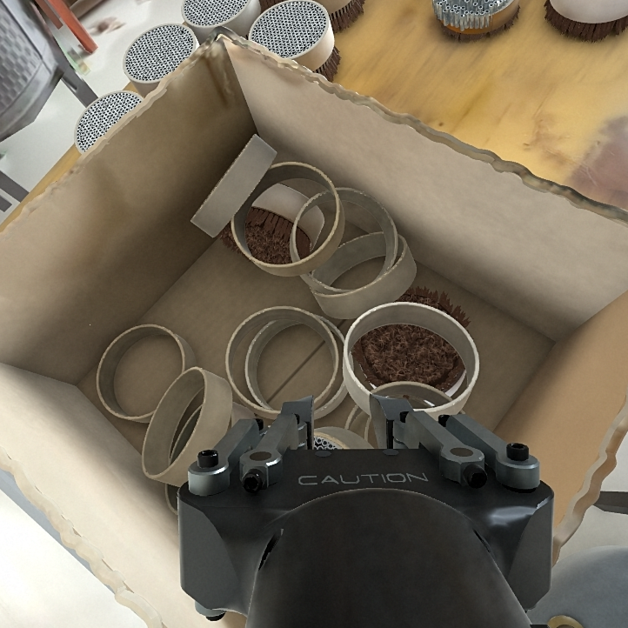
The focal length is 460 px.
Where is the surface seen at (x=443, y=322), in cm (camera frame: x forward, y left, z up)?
(33.8, -9.5, -0.6)

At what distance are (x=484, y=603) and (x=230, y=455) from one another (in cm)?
7.7

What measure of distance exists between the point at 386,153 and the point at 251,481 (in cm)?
26.3

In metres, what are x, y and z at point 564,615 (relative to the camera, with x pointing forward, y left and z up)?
(0.749, -0.404, -0.484)

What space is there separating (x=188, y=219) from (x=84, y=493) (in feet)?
0.825

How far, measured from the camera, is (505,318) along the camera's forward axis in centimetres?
39.5

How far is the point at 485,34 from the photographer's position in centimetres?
50.5

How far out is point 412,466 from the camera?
127 millimetres

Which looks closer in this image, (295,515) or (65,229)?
(295,515)

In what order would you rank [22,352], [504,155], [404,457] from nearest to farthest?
[404,457] → [22,352] → [504,155]

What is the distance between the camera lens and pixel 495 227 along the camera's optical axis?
305mm

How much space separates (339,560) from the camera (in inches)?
2.73

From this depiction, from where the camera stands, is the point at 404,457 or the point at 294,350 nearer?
the point at 404,457

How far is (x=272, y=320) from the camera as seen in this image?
1.340 ft

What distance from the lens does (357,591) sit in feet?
0.203

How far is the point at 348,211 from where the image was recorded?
17.43 inches

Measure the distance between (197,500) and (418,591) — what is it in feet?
0.212

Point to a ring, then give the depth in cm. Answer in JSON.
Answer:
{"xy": [385, 284], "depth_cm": 35.6}
